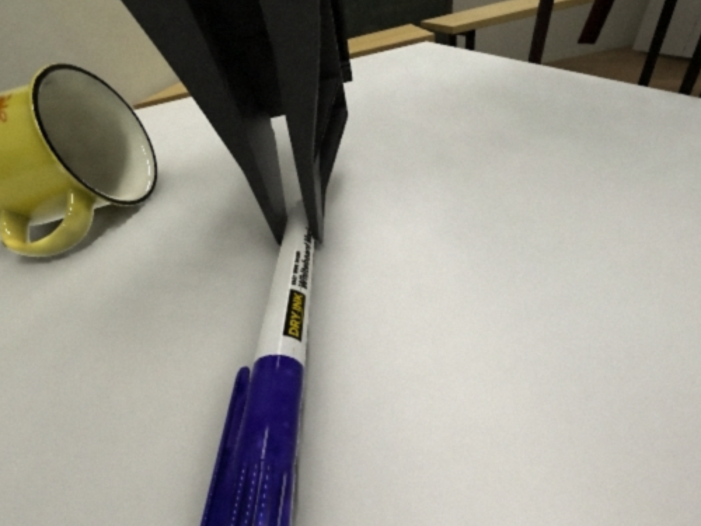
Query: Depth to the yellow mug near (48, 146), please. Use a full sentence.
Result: The image puts the yellow mug near (48, 146) at a depth of 150 mm.
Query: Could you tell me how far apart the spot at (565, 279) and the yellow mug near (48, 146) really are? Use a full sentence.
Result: Measured point to point, the spot at (565, 279) and the yellow mug near (48, 146) are 260 mm apart.
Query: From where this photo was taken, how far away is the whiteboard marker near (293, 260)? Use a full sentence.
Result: The whiteboard marker near (293, 260) lies at roughly 117 mm from the camera.
